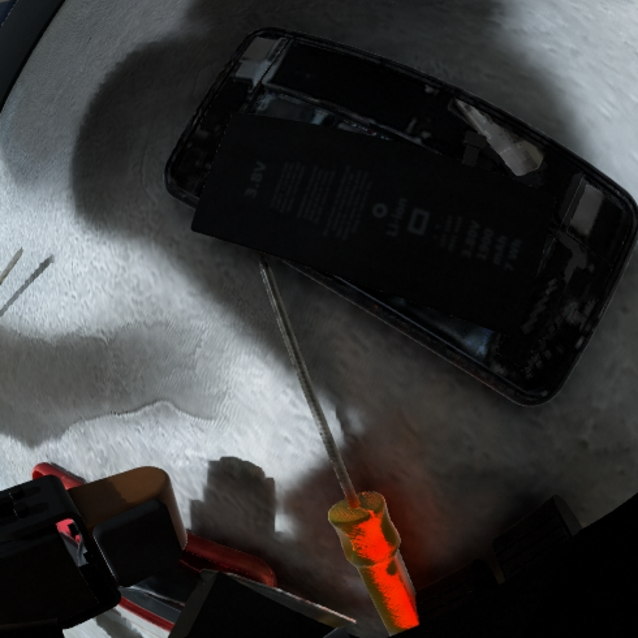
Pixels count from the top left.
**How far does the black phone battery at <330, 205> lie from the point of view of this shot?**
Maybe 9.0 cm.

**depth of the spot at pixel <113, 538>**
6.8 cm or so.

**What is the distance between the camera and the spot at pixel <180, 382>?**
About 11.9 cm.

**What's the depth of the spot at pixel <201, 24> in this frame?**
Its depth is about 11.1 cm.

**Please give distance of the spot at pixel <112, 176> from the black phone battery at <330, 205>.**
It's about 9.5 cm.

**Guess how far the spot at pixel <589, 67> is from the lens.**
I'd say 7.6 cm.

